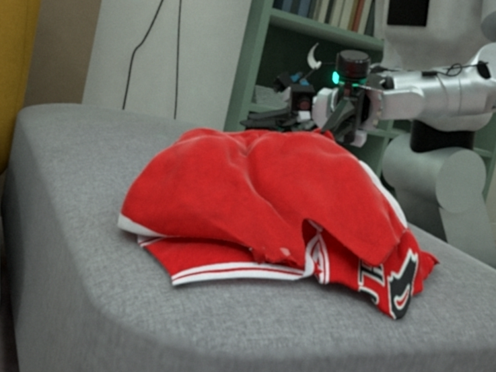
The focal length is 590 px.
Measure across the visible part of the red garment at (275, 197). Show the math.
Actual span ~ 27.4 cm
Edge pixels: (124, 197), (393, 197)
Apparent span = 393 - 124 = 269 px
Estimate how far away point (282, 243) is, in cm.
51.9
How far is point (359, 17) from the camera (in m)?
2.24
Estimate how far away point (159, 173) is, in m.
0.57
